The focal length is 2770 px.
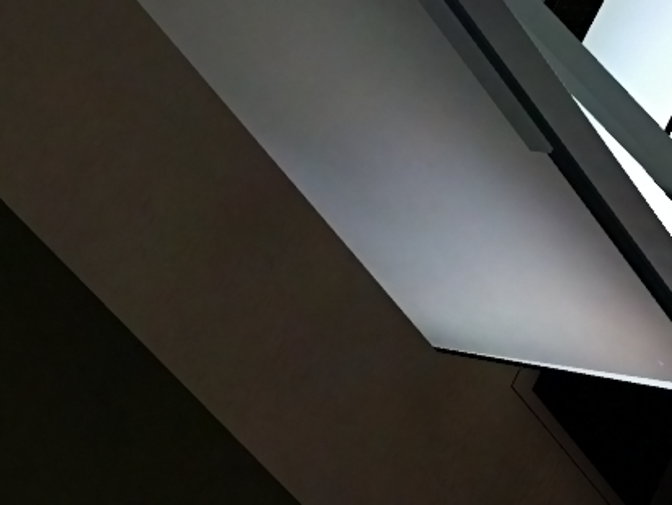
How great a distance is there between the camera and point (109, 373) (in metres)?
2.603

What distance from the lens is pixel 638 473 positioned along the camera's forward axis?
13.880 ft

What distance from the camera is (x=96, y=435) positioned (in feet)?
8.528

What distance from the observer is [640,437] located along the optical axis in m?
4.223

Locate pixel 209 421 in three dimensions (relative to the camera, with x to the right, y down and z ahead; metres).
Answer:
(-0.125, 0.166, 2.718)

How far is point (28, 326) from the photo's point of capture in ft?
8.250

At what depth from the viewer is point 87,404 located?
2585mm

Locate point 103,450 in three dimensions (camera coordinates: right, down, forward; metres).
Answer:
(-0.220, 0.187, 2.609)

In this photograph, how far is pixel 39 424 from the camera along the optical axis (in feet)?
8.335

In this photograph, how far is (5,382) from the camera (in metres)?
2.501

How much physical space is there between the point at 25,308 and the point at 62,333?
0.055 meters

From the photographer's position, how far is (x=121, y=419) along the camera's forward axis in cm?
262.2

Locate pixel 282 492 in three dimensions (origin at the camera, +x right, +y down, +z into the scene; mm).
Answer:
(-55, 245, 2816)
